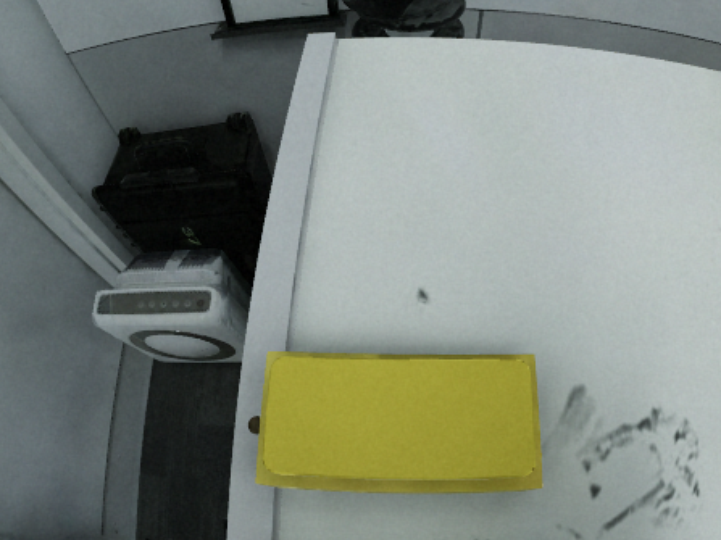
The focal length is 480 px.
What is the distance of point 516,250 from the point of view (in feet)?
0.468

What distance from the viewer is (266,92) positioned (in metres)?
1.251

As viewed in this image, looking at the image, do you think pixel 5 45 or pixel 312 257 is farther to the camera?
pixel 5 45

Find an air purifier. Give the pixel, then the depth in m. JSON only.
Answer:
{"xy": [149, 289], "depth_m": 1.221}

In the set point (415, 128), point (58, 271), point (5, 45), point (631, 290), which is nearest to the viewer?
point (631, 290)

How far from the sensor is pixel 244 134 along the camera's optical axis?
131.2 cm

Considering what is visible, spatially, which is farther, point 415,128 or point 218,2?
point 218,2

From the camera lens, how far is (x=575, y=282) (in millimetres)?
136

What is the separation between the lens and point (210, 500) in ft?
4.572

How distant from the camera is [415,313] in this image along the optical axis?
5.36 inches

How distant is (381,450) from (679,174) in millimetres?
148

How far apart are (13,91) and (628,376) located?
1291 millimetres

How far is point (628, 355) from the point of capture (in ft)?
0.405

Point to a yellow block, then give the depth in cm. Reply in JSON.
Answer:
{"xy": [483, 436], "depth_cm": 9.6}

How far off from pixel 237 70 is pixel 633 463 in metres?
1.278

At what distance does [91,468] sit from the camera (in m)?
1.358

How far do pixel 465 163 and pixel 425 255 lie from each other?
3.9cm

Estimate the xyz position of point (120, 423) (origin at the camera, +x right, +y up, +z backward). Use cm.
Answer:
(-86.6, -53.3, -152.6)

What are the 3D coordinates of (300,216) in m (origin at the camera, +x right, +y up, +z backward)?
(-0.019, 0.017, -0.152)
